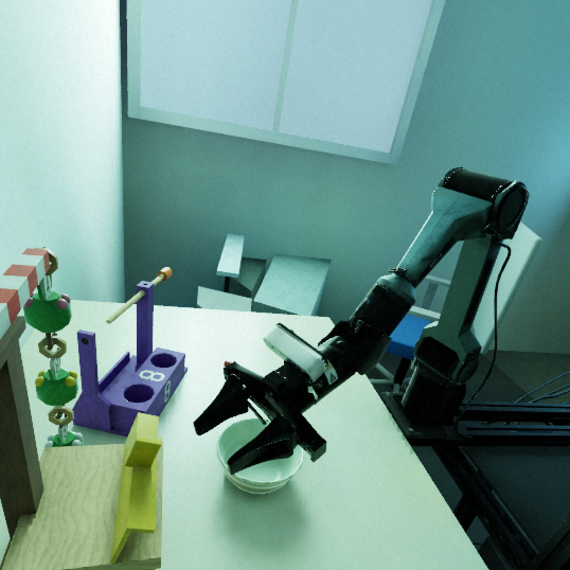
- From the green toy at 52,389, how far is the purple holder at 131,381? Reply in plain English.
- Straight-line distance, the green toy at 52,389 to the purple holder at 131,381: 249 mm.
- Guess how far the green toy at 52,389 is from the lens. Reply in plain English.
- The green toy at 52,389 has a depth from the camera of 384 mm.
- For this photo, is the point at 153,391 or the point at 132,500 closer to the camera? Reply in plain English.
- Of the point at 132,500 and the point at 153,391, the one nearer the lens is the point at 132,500.
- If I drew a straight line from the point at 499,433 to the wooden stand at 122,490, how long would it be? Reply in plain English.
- The vector from the point at 499,433 to the wooden stand at 122,490 has a length of 703 mm.
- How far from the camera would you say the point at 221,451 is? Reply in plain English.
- From where the picture was taken, the point at 221,451 is about 547 mm away.
